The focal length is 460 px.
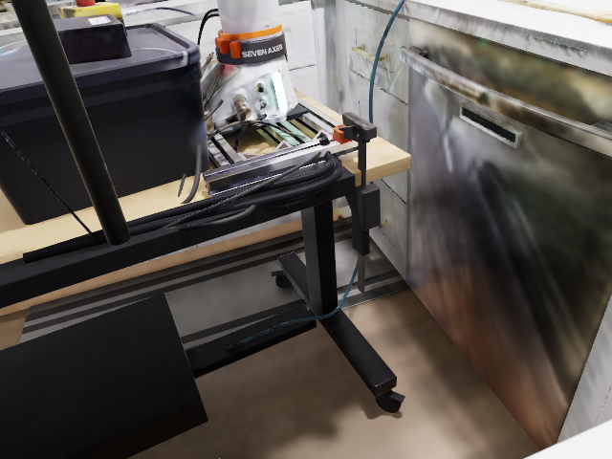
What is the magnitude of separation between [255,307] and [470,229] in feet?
2.702

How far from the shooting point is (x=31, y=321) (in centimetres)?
161.5

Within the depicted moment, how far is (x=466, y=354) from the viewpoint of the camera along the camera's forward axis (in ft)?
3.736

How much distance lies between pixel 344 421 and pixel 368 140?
2.597ft

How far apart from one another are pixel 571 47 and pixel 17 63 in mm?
797

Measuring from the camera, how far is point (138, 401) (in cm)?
100.8

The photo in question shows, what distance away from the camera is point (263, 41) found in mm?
816

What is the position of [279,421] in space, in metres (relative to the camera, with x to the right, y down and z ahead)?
(-0.069, 0.504, 1.197)

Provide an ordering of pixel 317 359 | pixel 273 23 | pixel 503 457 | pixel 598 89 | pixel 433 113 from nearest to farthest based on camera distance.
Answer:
pixel 598 89 < pixel 273 23 < pixel 433 113 < pixel 503 457 < pixel 317 359

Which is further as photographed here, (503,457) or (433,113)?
(503,457)

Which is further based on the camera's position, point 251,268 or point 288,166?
point 251,268

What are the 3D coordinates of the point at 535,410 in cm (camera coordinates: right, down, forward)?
(46.0, 36.3, 91.2)

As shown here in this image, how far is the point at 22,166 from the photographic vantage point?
638 millimetres

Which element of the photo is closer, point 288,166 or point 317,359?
point 288,166

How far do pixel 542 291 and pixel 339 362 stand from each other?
26.75 inches

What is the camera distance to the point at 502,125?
76.8 centimetres

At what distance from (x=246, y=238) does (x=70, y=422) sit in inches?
38.08

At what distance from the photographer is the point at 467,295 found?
3.456 ft

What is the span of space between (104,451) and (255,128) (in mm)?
737

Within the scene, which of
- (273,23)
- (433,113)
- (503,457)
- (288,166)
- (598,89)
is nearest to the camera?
(598,89)

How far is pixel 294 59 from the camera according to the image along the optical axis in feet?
4.646

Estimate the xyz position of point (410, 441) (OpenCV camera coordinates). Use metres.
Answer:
(0.256, 0.517, 1.113)

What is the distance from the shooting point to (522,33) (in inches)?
25.76
